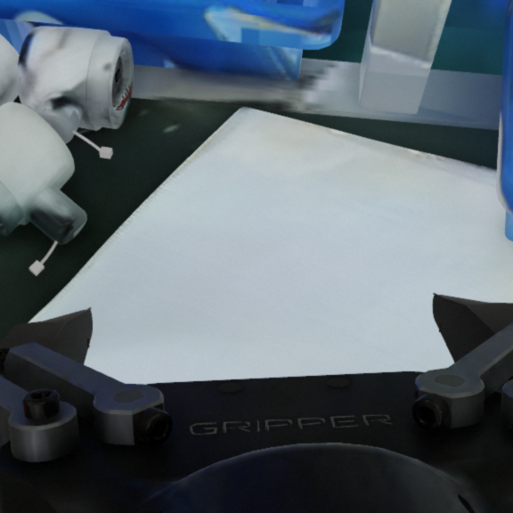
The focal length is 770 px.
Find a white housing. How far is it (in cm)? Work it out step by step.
Location: (51, 84)
Opposite edges: (17, 65), (129, 102)
Size in the image = √((129 − 17)² + (102 − 65)²) = 118 px
True size ≈ 7.2 cm
Depth = focal length × true size ÷ size in the image = 770 × 7.2 ÷ 118 = 47.0 cm
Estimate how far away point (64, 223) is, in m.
0.419
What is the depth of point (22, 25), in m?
0.483
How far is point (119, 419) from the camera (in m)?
0.117
